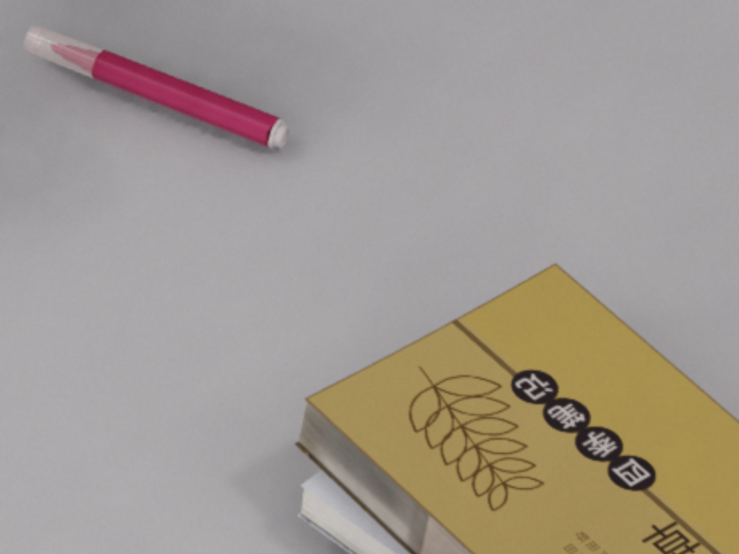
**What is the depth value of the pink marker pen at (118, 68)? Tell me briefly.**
The depth of the pink marker pen at (118, 68) is 1.90m.

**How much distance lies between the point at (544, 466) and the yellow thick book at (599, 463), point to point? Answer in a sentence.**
Measured point to point, the point at (544, 466) and the yellow thick book at (599, 463) are 0.02m apart.

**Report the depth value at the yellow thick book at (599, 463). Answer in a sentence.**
From the look of it, the yellow thick book at (599, 463) is 1.70m from the camera.

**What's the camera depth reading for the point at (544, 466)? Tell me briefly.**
The scene depth at the point at (544, 466) is 1.70m.

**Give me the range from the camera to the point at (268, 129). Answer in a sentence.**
The z-distance from the camera to the point at (268, 129) is 1.88m.

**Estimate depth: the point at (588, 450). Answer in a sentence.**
The distance between the lens and the point at (588, 450) is 1.71m.

